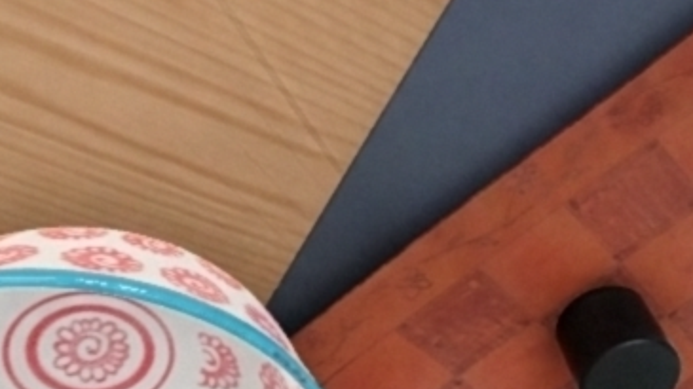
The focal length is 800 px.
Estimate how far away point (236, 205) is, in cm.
20.5
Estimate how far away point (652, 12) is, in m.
0.195
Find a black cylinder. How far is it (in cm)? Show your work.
Pixel: (608, 346)
Edges: (571, 374), (662, 329)
Span in the image = sqrt((662 - 571)**2 + (374 - 329)**2) = 102 px
Physical span ~ 2.8 cm
Distance from the camera = focal length * physical span / span in the image = 800 * 2.8 / 102 = 22.0 cm
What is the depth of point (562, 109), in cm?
20.4
